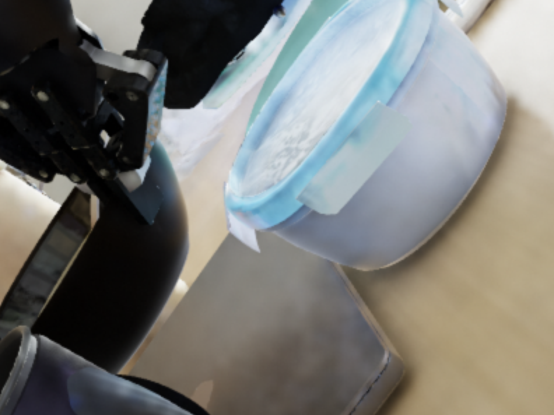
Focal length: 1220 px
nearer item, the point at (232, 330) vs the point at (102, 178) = The point at (102, 178)
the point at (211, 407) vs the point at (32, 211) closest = The point at (211, 407)
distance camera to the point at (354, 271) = 69.7 cm
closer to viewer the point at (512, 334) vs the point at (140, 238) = The point at (512, 334)
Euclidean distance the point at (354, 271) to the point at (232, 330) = 10.6 cm
